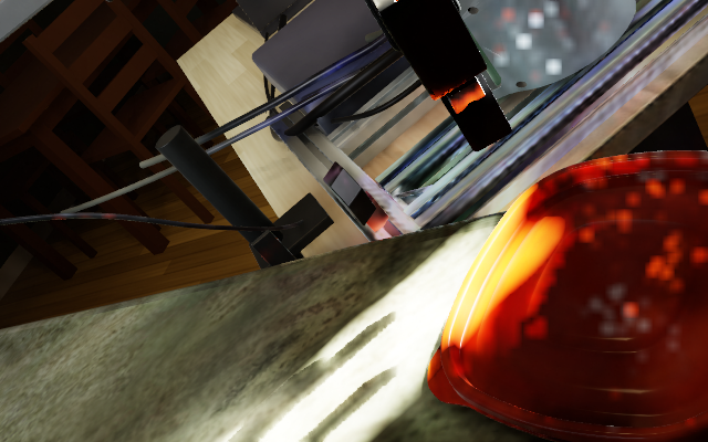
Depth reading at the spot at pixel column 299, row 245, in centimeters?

73.8 centimetres

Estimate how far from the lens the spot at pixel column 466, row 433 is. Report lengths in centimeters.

32.7 centimetres

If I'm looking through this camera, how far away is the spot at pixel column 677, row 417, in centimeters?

27.2 centimetres

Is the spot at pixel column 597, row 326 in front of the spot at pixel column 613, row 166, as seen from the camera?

yes

